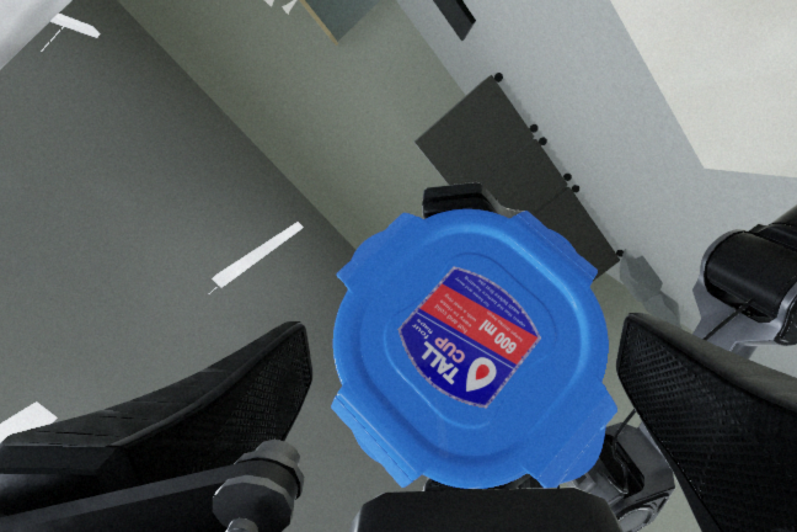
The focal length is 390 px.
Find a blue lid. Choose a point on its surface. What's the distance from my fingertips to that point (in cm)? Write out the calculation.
Where the fingertips would meet: at (461, 343), depth ≈ 12.4 cm
Blue lid: at (483, 334), depth ≈ 12.5 cm
Forward = object depth - fingertip depth = 12.5 - 12.4 = 0.1 cm
Right of the fingertips ≈ 0.7 cm
Down from the fingertips ≈ -0.3 cm
Distance = √(forward² + right² + down²) = √(0.1² + 0.7² + (-0.3)²) = 0.8 cm
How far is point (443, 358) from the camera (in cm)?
12.2
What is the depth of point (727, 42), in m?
0.450
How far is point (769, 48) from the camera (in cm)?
41.2
